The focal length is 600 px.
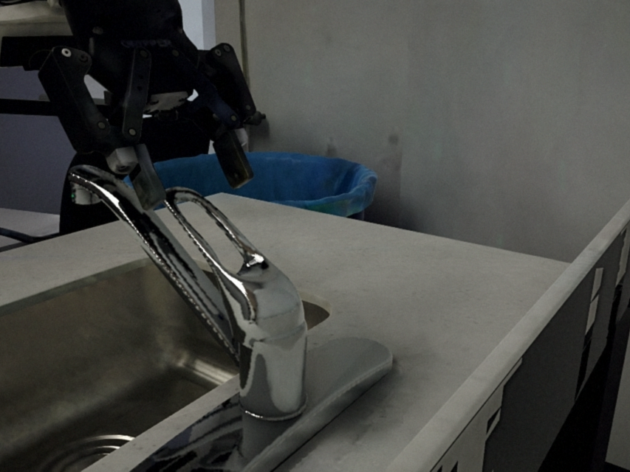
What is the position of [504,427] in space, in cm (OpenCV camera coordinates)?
(8.9, 9.0, 28.3)

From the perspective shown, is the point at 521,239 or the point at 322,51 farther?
the point at 322,51

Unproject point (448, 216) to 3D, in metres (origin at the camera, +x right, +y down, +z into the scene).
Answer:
(0.265, -0.039, 1.193)

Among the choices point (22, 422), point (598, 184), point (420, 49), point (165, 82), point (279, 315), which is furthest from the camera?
point (420, 49)

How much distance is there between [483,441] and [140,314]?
0.515m

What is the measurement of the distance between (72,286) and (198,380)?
0.193m

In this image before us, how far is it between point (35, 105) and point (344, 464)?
40.06 inches

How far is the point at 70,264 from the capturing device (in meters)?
0.679

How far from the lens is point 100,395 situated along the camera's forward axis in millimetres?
683

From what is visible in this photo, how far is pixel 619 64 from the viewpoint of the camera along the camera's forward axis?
2.228 feet

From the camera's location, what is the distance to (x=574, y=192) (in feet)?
2.534

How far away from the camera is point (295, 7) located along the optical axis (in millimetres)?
1543

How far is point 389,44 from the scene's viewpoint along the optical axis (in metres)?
1.419

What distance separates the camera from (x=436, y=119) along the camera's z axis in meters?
1.238

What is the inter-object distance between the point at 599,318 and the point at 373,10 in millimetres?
1128

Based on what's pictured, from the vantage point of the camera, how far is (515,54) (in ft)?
2.977

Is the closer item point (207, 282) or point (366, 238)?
point (207, 282)
